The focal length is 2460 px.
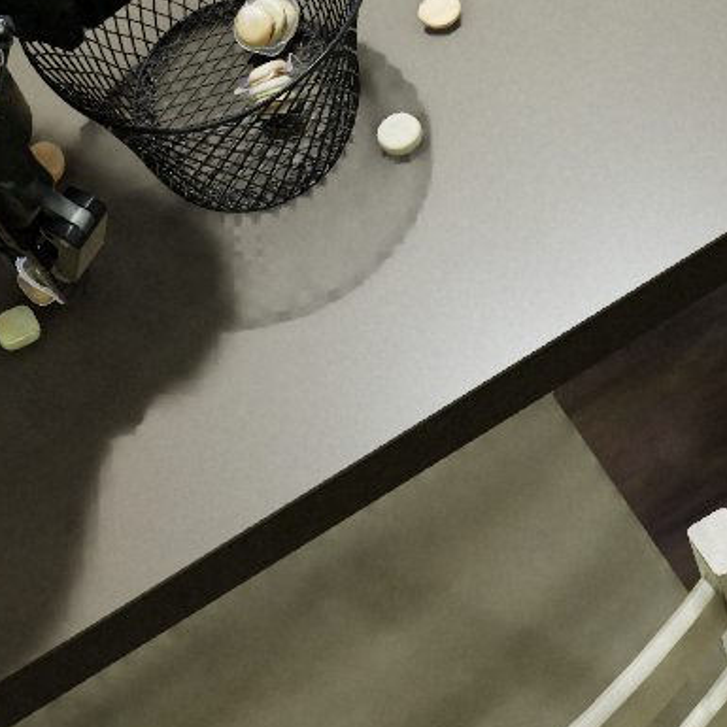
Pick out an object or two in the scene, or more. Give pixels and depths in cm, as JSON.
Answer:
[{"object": "cream-white sweet", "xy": [393, 129], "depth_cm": 129.9}, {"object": "black wire basket", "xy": [346, 36], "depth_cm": 123.1}]

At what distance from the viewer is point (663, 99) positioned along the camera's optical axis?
127.4cm

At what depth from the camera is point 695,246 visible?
122.3 centimetres

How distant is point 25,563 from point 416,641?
32.8cm

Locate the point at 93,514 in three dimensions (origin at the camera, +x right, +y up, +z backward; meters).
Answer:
(-0.135, -0.076, -1.237)

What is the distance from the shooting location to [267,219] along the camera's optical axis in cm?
130.3

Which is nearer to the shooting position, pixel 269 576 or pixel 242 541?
pixel 242 541

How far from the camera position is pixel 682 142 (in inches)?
49.49

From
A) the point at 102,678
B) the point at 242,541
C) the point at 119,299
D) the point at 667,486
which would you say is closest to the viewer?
the point at 242,541

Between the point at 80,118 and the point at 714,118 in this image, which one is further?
the point at 80,118

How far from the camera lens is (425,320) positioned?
1.243 meters

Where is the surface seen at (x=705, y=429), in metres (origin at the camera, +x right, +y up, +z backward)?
(0.306, -0.059, -2.217)

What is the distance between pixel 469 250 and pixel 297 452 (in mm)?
138

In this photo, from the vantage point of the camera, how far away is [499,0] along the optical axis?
1.337 meters

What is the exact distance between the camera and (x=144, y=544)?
122.0 cm

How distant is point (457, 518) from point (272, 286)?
0.295 metres

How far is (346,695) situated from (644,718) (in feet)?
1.282

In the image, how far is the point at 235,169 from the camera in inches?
52.21
